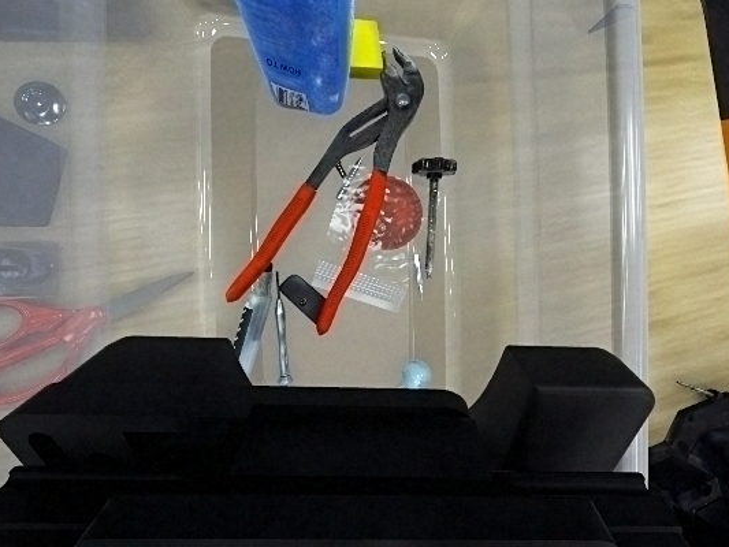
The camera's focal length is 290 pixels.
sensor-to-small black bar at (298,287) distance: 23.6 centimeters
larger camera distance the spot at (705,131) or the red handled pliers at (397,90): The spot at (705,131)
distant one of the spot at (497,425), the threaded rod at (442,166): The threaded rod at (442,166)
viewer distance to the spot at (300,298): 23.6 centimeters
